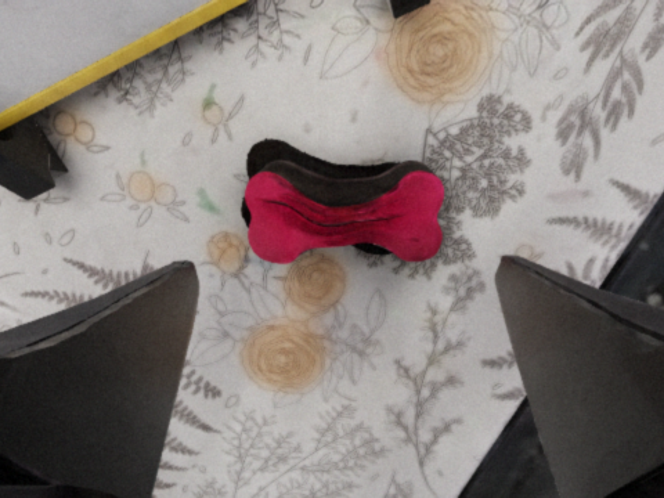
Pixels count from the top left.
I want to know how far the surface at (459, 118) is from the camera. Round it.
0.20 m
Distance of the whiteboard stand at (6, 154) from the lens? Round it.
0.17 m
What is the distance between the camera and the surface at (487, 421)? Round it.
0.25 m
